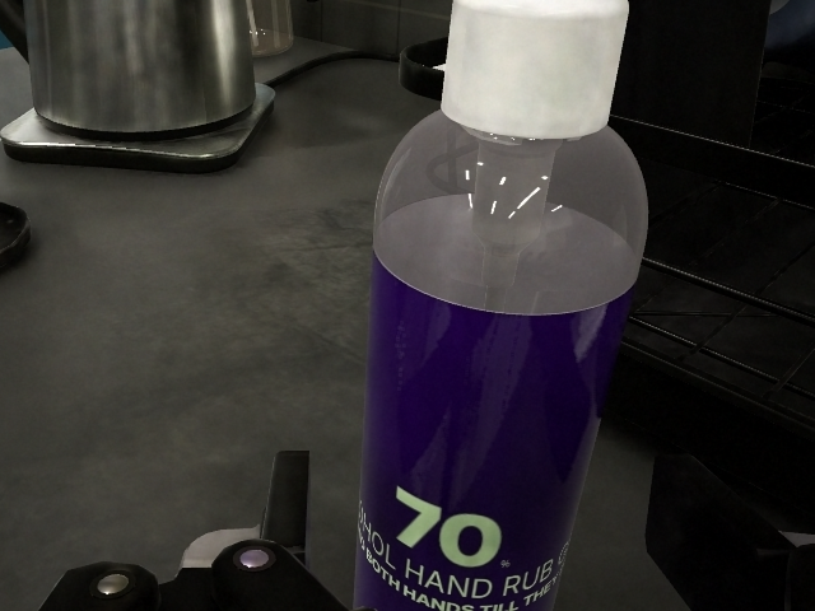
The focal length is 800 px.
> Ignoring left-right and up-down, how far ahead of the fingers along the approach axis is the point at (723, 472)?
112 mm in the pointing direction.
> How far must I translate sideways so my jaws align with the point at (68, 134)?
Should be 197 mm to the left.
> tcp to the black dish rack near (797, 180) along the approach axis, how far
51 mm.
> Find the gripper displacement, left-right and up-down in the camera view, that aligns it with the black dish rack near (797, 180).
89 mm to the right and 57 mm up, roughly.
> Which direction and how far sideways to align the fingertips with the point at (723, 472)?
Estimate: 113 mm to the right.
> How far forward, along the gripper's axis, is the point at (68, 134) from the tips of the jaws?
384 mm more.
